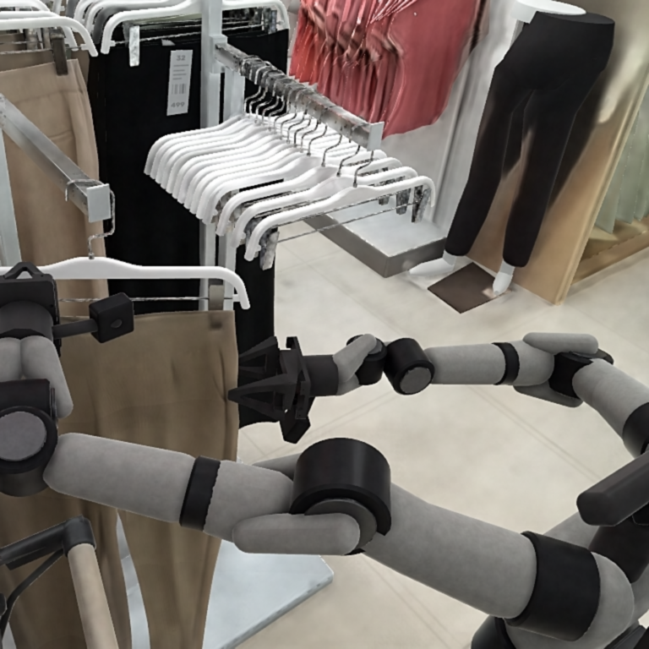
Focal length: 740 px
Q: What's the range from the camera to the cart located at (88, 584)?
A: Roughly 75.2 cm from the viewpoint.
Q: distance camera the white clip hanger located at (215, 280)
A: Roughly 89.0 cm.
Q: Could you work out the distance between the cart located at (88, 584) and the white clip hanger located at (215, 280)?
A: Close to 36.3 cm.
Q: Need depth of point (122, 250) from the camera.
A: It's about 133.5 cm away.
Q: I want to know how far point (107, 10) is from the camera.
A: 116.0 cm from the camera.
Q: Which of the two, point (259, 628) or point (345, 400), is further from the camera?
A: point (345, 400)
